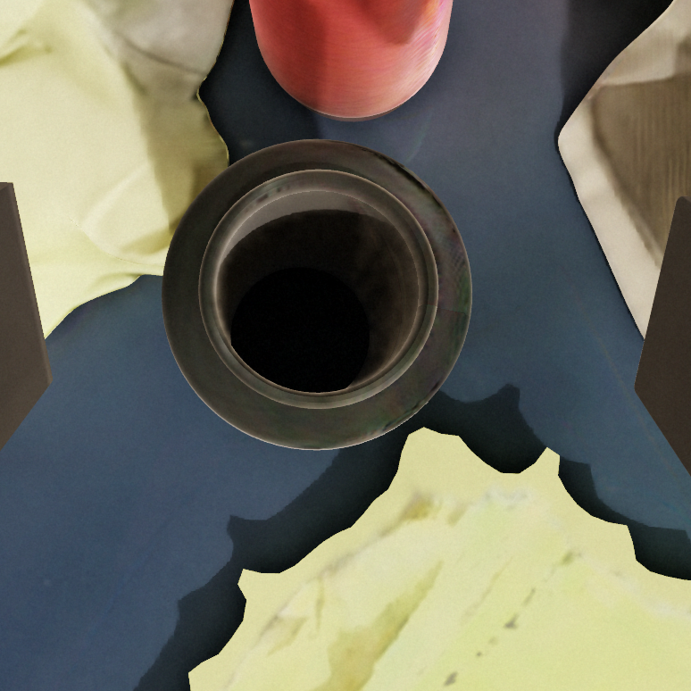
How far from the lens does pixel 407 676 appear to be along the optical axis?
20.0 cm

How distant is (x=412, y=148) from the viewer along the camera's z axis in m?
0.223

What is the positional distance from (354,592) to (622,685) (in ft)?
0.261

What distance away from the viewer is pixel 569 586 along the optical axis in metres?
0.202

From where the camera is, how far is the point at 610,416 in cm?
22.0

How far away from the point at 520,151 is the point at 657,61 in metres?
0.046

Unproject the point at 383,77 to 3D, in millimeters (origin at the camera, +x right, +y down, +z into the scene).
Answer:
(10, -71, 188)

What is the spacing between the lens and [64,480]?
0.222 meters

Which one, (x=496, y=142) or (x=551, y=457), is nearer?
(x=551, y=457)

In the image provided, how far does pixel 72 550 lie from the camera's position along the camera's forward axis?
221mm

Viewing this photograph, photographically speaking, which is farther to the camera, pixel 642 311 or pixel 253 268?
pixel 642 311

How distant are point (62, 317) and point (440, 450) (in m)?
0.117

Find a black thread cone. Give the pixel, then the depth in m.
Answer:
[376, 201], 0.102 m

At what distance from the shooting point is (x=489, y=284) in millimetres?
222

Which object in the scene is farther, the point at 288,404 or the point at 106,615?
the point at 106,615

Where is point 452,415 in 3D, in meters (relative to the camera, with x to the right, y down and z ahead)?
(0.033, 0.022, 0.220)

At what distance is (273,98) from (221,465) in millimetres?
116

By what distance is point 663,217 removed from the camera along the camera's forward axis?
208 millimetres
